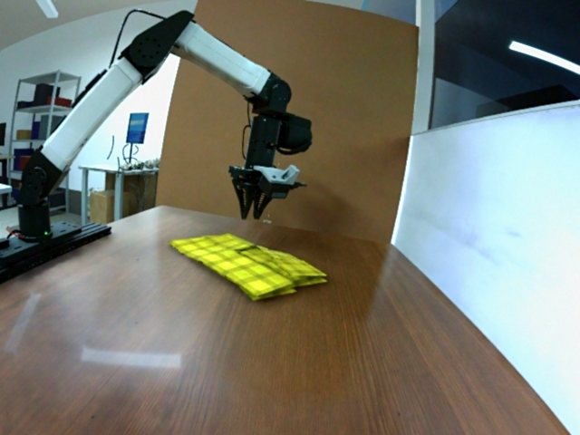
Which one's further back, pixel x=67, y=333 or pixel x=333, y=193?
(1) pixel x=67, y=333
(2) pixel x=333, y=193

2

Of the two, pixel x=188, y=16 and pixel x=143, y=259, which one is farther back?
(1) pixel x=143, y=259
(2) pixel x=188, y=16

1

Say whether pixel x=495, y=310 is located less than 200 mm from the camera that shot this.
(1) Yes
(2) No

2

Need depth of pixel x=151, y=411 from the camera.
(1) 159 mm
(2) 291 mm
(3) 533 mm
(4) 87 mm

1

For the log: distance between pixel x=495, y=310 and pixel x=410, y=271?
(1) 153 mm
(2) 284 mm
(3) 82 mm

2

